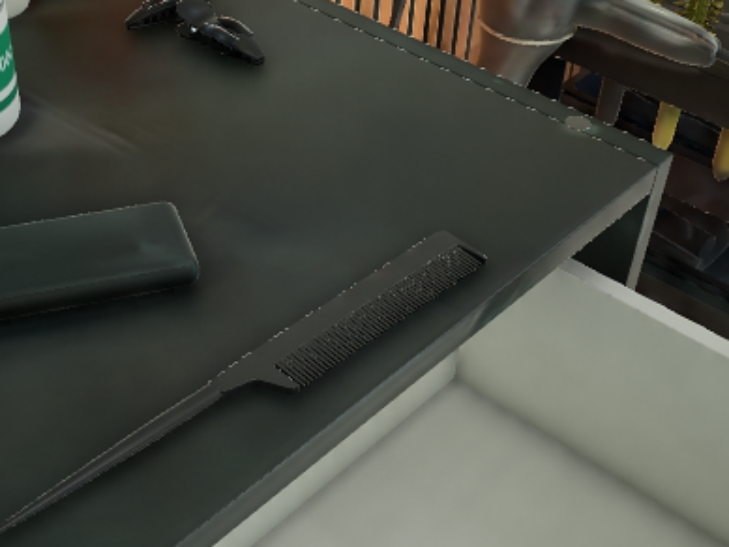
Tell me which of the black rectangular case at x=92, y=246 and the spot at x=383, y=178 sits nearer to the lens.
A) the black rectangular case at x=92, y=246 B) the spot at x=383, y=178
A
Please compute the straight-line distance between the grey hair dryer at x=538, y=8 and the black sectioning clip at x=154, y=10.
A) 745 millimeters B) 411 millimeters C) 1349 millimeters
B
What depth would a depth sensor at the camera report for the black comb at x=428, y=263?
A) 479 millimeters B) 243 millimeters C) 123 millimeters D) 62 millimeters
A
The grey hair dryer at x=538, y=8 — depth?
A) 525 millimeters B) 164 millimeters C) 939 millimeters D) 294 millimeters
C
